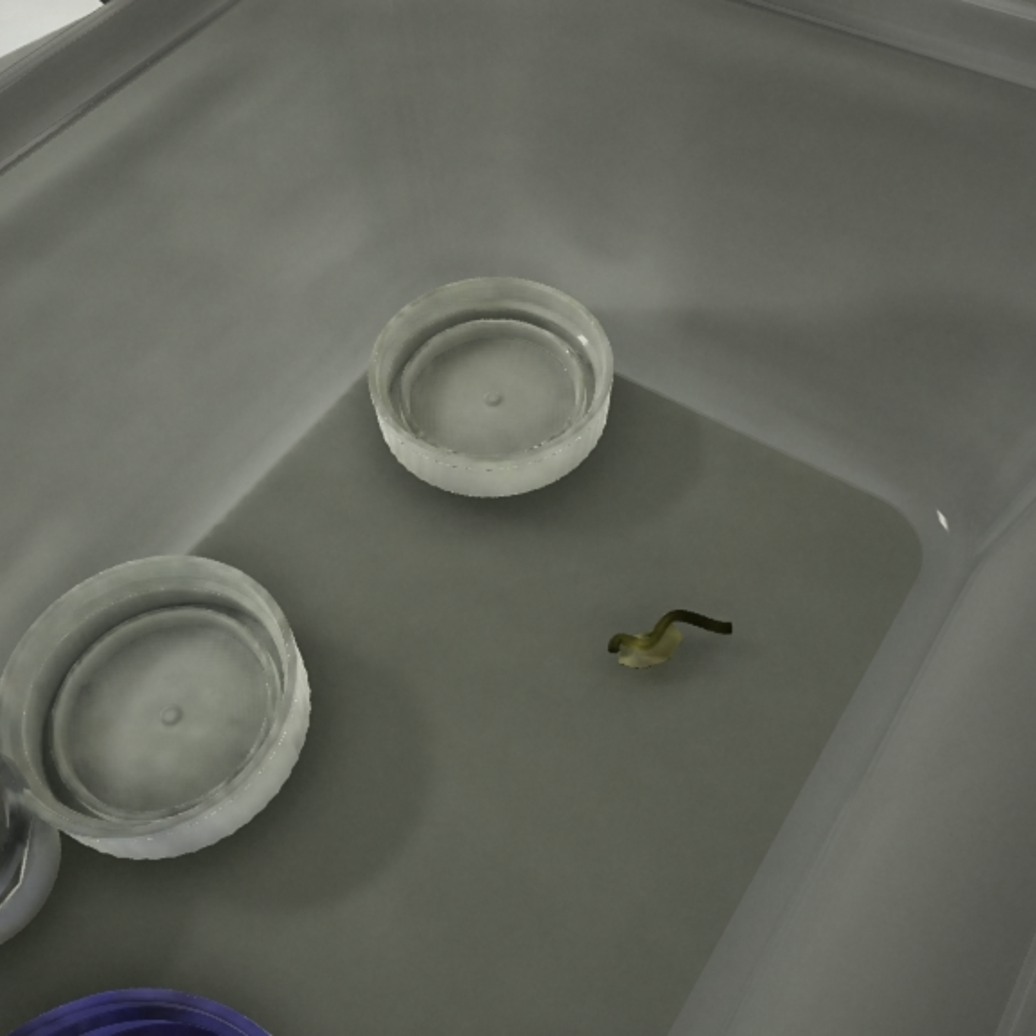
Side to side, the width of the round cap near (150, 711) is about 3.2 centimeters.
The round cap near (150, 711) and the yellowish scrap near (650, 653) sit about 5.8 centimeters from each other.
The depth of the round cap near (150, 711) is 11.4 centimeters.
